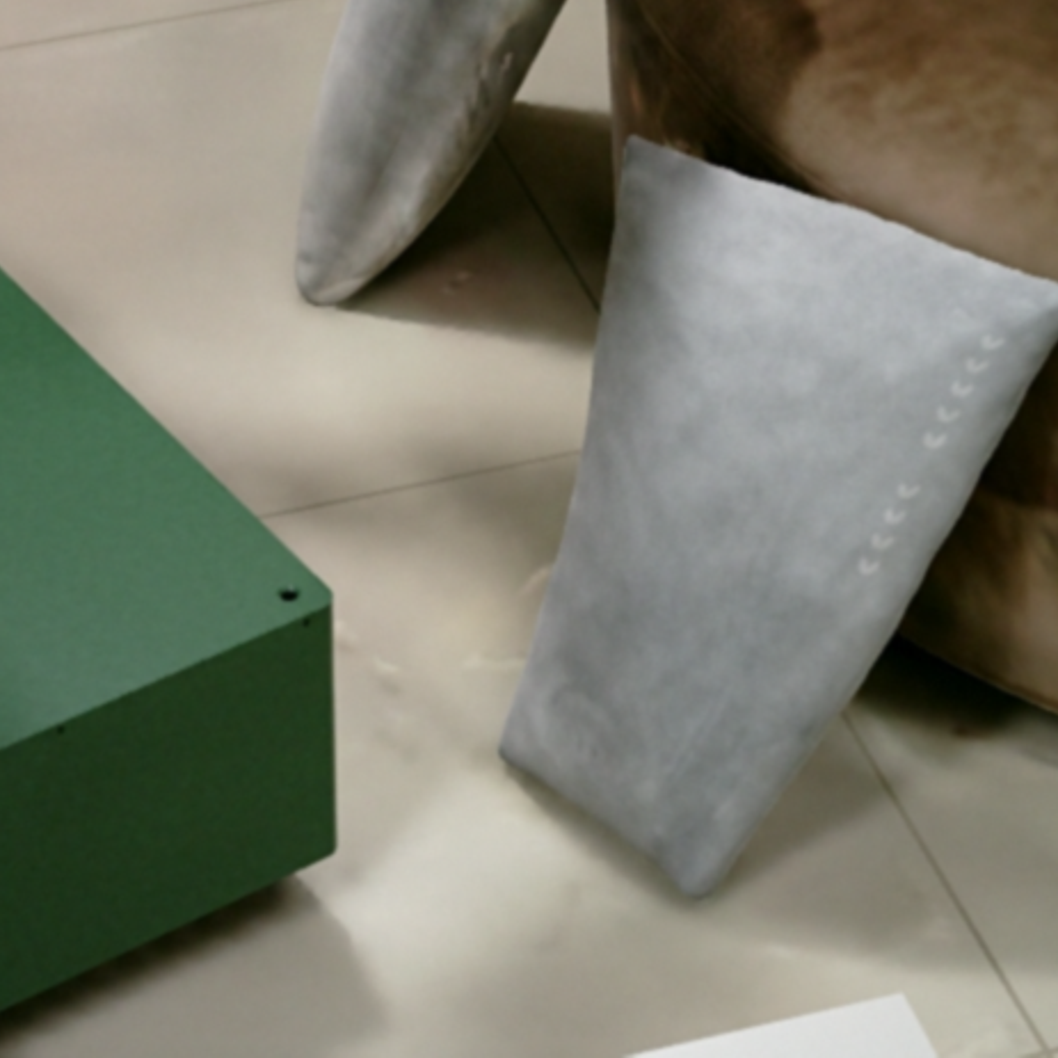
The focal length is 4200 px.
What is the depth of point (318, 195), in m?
2.892
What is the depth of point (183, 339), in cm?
289.3
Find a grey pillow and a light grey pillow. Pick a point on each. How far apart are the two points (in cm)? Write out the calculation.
Grey pillow: at (686, 700), depth ≈ 241.0 cm
Light grey pillow: at (385, 81), depth ≈ 281.6 cm
Difference in the image plane ≈ 43.5 cm
Depth difference = 281.6 − 241.0 = 40.6 cm
Straight-line distance = √(difference in the image plane² + depth difference²) = √(43.5² + 40.6²) = 59.5 cm
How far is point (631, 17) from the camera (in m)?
2.578
